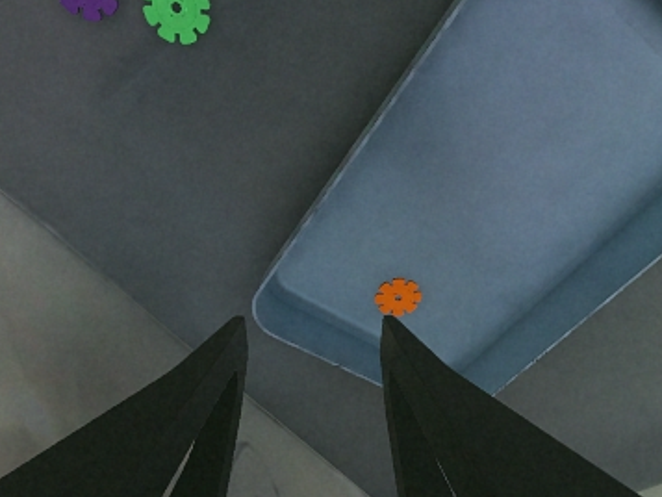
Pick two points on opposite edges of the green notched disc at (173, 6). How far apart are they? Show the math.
Real span ≈ 3.1 cm
Edge pixels: (144, 6), (209, 6)
Span in the image = 209 - 144 = 65 px
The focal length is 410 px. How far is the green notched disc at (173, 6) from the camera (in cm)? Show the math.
Distance = focal length * real span / span in the image = 410 * 3.1 / 65 = 19.6 cm
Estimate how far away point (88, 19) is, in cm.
19.9
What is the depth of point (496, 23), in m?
0.205
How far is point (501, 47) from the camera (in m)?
0.210
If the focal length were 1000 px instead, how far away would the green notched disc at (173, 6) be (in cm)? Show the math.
Distance = focal length * real span / span in the image = 1000 * 3.1 / 65 = 47.7 cm
